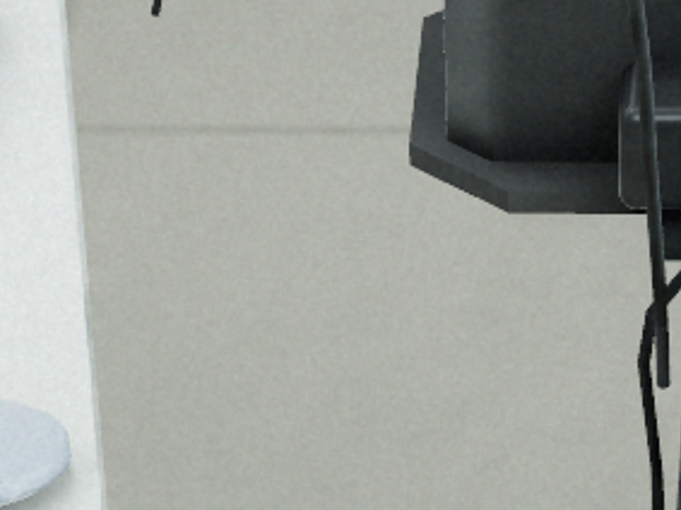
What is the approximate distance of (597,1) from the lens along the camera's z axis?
4.487 ft

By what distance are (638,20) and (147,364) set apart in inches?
69.00

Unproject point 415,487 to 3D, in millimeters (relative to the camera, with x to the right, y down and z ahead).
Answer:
(33, 104, 2804)

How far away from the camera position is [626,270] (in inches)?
117.29

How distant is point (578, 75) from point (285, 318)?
1575 millimetres

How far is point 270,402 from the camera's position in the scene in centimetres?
287.6

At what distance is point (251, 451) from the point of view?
2837 millimetres

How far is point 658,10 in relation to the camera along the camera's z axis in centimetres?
136.8

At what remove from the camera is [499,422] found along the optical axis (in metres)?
2.85

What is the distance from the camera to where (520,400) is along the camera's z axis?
2.87 meters

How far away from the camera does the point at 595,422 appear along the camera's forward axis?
2850 mm

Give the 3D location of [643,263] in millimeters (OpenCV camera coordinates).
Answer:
(145, 4, 2985)

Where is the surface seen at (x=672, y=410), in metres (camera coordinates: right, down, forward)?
(0.152, 0.071, 2.858)

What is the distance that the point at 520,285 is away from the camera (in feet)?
9.74
